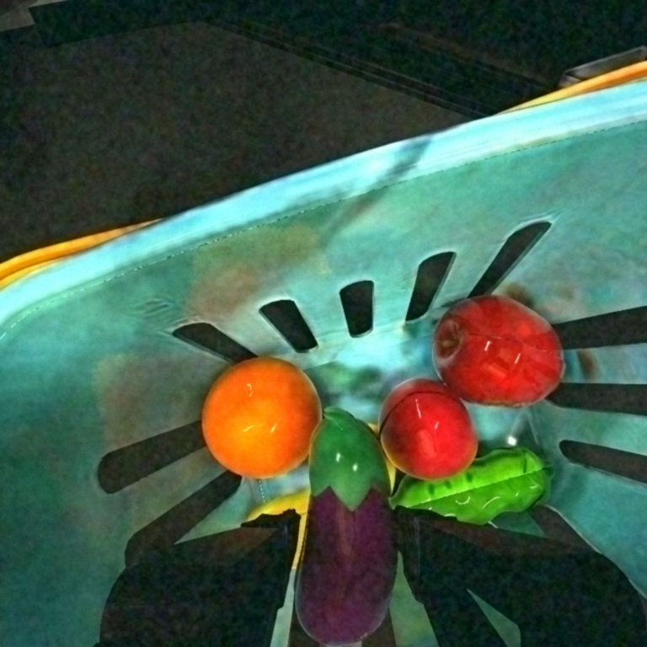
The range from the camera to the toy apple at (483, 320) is 14.9 centimetres.
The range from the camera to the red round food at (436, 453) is 14.7 centimetres.
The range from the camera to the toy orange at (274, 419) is 14.5 centimetres.
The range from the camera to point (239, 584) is 6.6 centimetres.
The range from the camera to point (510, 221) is 10.9 centimetres.
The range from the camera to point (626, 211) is 10.9 centimetres.
